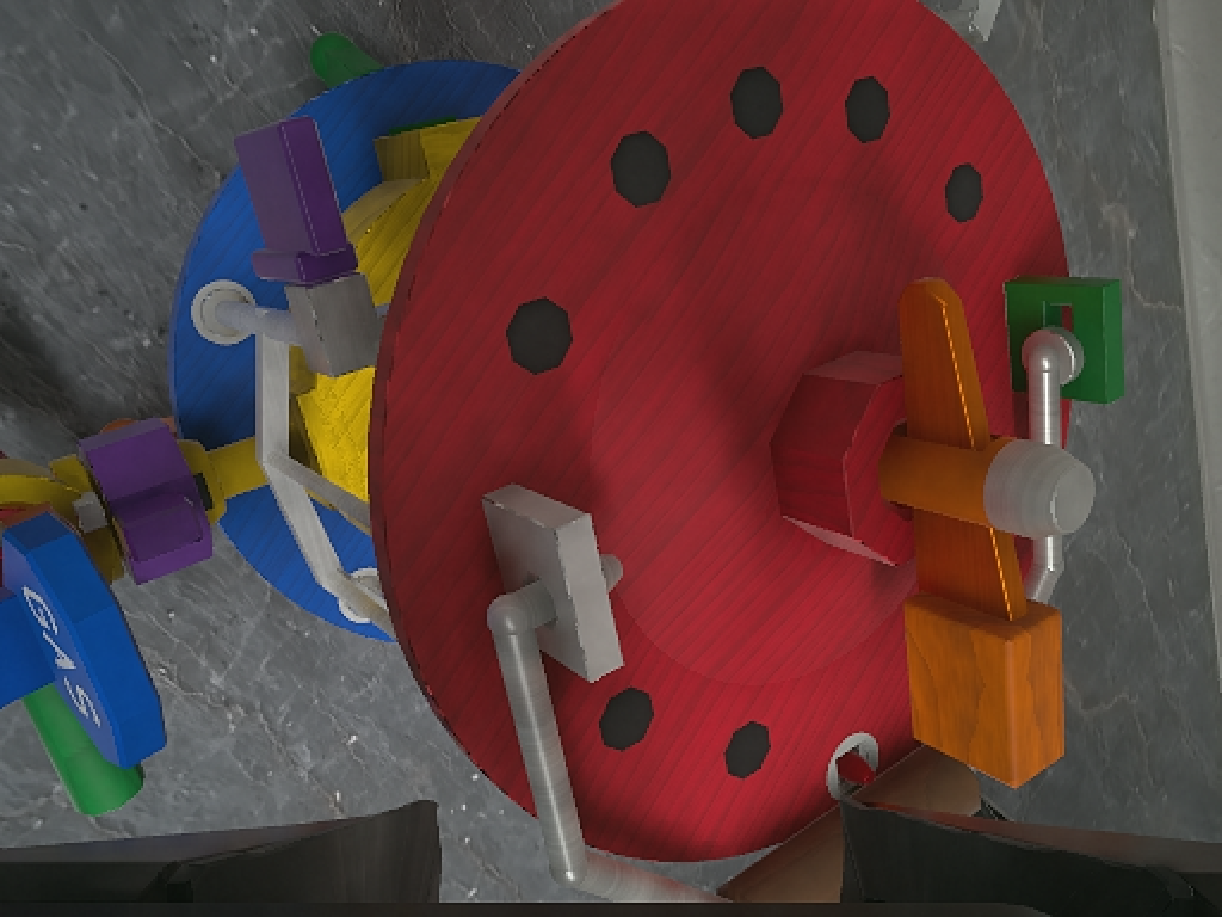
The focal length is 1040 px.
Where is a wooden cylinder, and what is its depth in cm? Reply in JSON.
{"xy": [910, 469], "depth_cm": 16.3}
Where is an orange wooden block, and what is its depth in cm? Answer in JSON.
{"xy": [984, 667], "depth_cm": 16.2}
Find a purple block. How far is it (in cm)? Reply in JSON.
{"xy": [139, 457], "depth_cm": 22.8}
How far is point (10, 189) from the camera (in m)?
0.28
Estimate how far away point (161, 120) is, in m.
0.30
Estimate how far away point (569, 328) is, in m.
0.16
